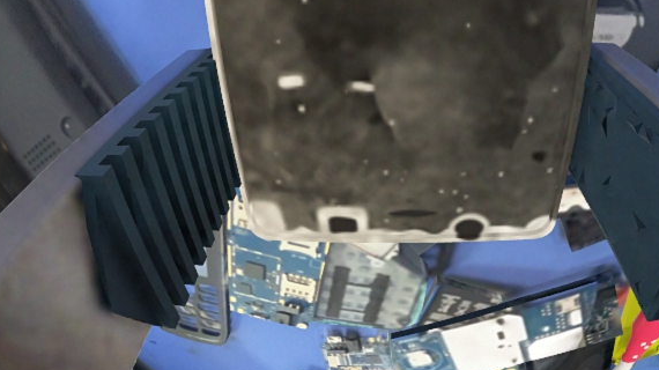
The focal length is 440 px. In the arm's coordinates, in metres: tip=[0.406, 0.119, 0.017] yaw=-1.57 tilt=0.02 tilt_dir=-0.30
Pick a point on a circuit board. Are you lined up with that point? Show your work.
Circuit board: at (473, 353)
Going straight down, the gripper lands at: (399, 41)
Error right in the image ≈ 0.032 m
Error up in the image ≈ -0.149 m
Image right, in the arm's axes = (cos(yaw), sin(yaw)) = (cos(-1.57), sin(-1.57)) = (0.001, -1.000)
Image up, in the arm's axes = (-sin(yaw), cos(yaw)) = (1.000, 0.001)
Move = error right × image right + error up × image up = 0.032 × (0.001, -1.000) + (-0.149) × (1.000, 0.001) = (-0.149, -0.032) m
Goal = tip + move = (0.406, 0.119) + (-0.149, -0.032) = (0.257, 0.087) m
Distance to move = √((-0.149)² + (-0.032)²) = 0.152 m
Lined up (within 0.02 m)? 0.152 ≥ 0.02, so no
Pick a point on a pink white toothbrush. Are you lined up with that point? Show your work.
Pink white toothbrush: at (641, 331)
Going straight down, the gripper lands at: (399, 41)
Error right in the image ≈ 0.114 m
Error up in the image ≈ -0.138 m
Image right, in the arm's axes = (cos(yaw), sin(yaw)) = (cos(-1.57), sin(-1.57)) = (0.001, -1.000)
Image up, in the arm's axes = (-sin(yaw), cos(yaw)) = (1.000, 0.001)
Move = error right × image right + error up × image up = 0.114 × (0.001, -1.000) + (-0.138) × (1.000, 0.001) = (-0.138, -0.114) m
Goal = tip + move = (0.406, 0.119) + (-0.138, -0.114) = (0.268, 0.005) m
Distance to move = √((-0.138)² + (-0.114)²) = 0.179 m
Lined up (within 0.02 m)? 0.179 ≥ 0.02, so no
